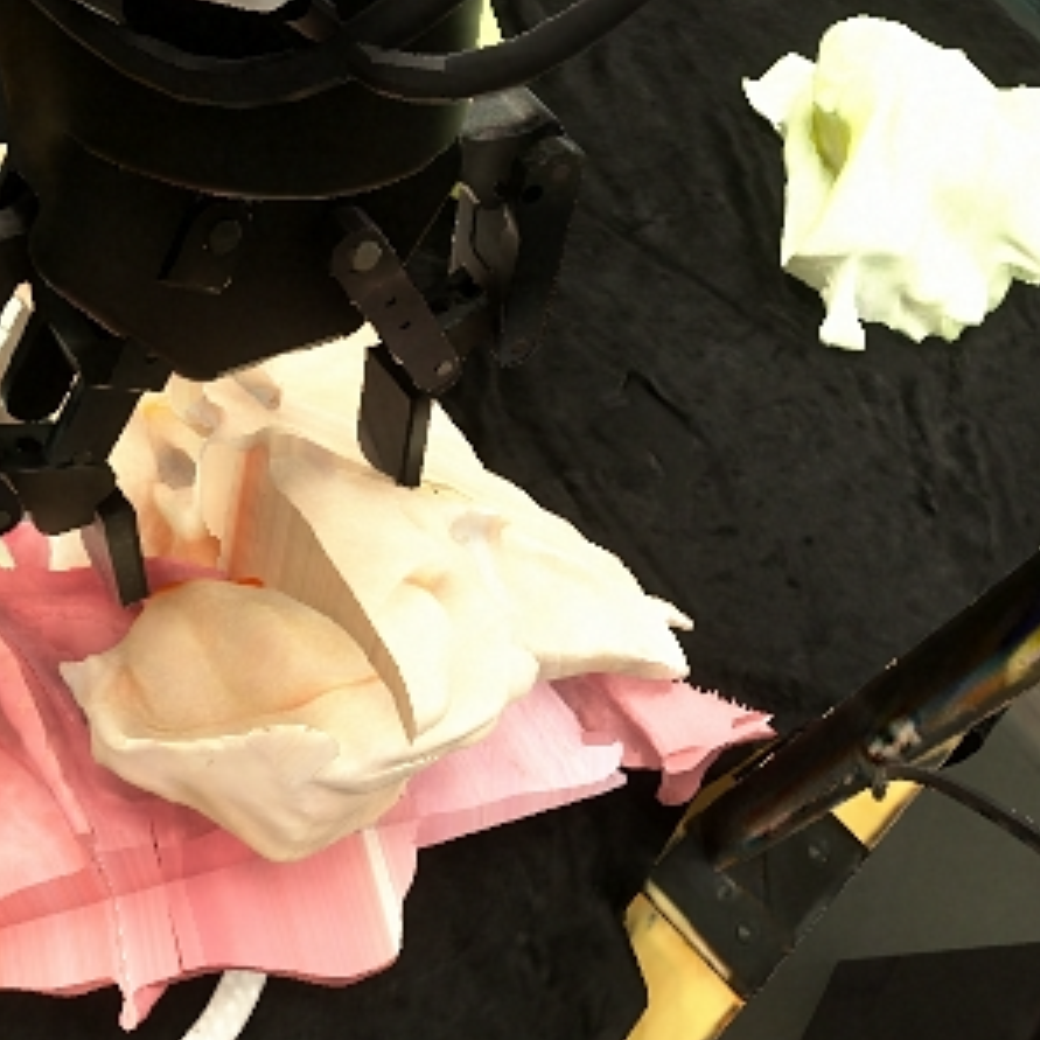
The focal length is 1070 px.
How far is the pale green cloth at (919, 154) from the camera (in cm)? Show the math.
Real span ~ 15.6 cm
Edge pixels: (891, 21), (958, 335)
Span in the image = sqrt((958 - 891)**2 + (335 - 21)**2) = 321 px
Distance from the camera = focal length * real span / span in the image = 1070 * 15.6 / 321 = 52.0 cm
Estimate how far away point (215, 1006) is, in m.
0.325
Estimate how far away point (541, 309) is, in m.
0.254
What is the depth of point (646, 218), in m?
0.545
